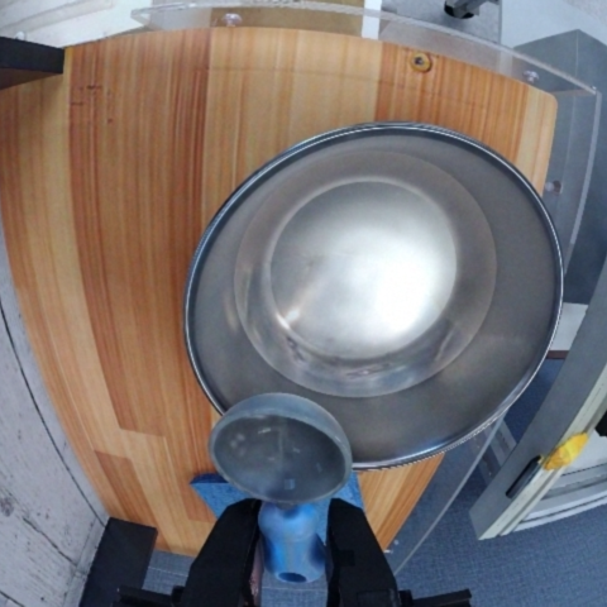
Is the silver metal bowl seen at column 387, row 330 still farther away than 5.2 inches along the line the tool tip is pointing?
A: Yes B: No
B
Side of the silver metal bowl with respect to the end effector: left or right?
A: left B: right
B
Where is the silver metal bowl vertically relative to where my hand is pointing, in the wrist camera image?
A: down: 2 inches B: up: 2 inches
B
